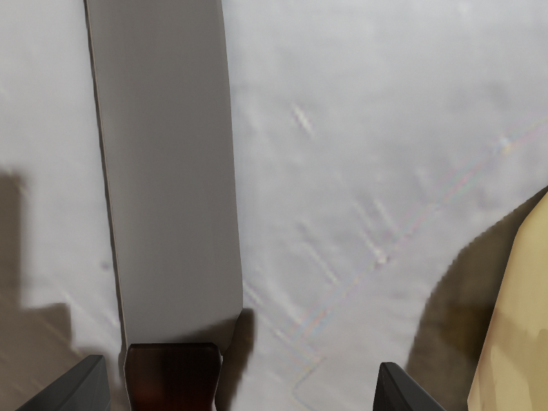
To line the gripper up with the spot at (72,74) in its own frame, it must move 45 millimetres up.
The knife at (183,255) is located 61 millimetres from the end effector's fingertips.
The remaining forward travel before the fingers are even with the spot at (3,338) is 62 millimetres.
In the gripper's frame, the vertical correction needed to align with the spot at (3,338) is 41 millimetres down.
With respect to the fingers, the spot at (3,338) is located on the left.
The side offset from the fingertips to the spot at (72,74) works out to 47 millimetres left.
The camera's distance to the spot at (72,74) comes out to 146 millimetres.
